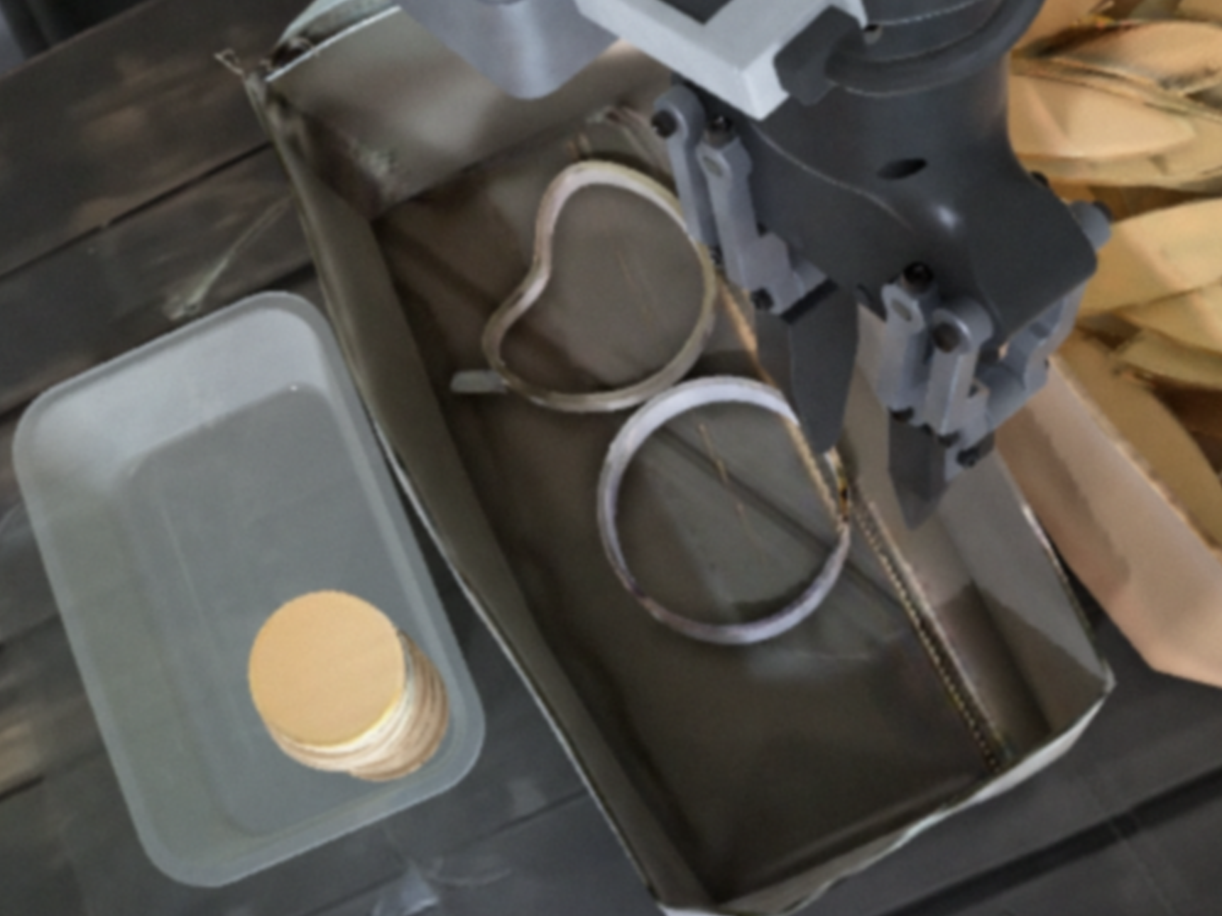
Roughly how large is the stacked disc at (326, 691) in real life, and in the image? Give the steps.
Actual size ≈ 4.7 cm
Opposite edges: (326, 590), (326, 749)
Size in the image = 749 - 590 = 159 px
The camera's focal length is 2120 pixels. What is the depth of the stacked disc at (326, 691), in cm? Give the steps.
Depth = focal length * actual size / size in the image = 2120 * 4.7 / 159 = 62.7 cm
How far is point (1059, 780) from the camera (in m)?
0.670
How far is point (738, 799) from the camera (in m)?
0.686
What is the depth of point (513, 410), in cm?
73.7
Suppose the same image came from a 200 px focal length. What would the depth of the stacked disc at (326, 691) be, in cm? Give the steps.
Depth = focal length * actual size / size in the image = 200 * 4.7 / 159 = 5.9 cm
